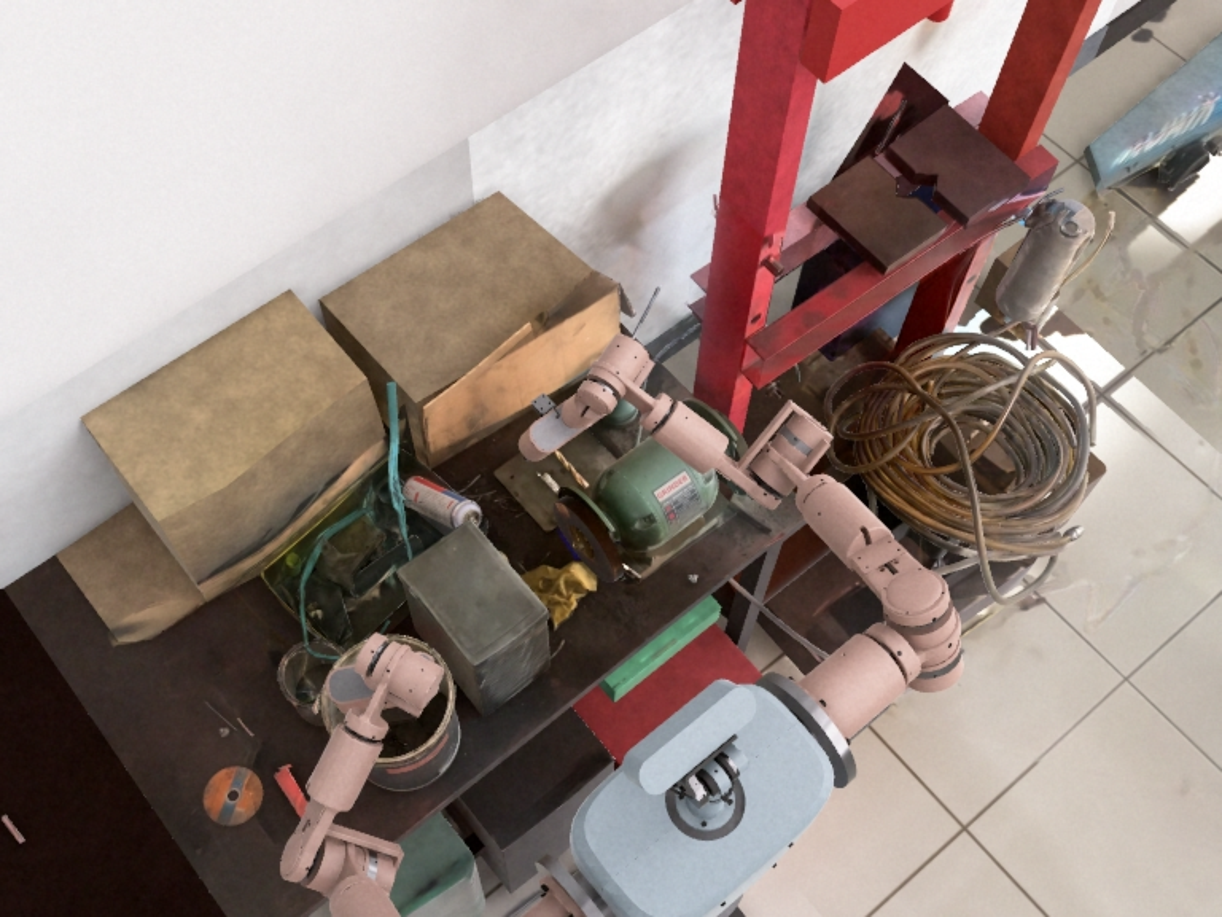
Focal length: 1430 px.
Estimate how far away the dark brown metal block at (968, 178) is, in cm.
270.0
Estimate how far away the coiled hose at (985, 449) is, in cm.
285.4
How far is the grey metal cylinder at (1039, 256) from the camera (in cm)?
275.4
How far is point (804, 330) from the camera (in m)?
2.495
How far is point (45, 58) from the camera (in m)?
1.638
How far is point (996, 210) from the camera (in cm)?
266.0
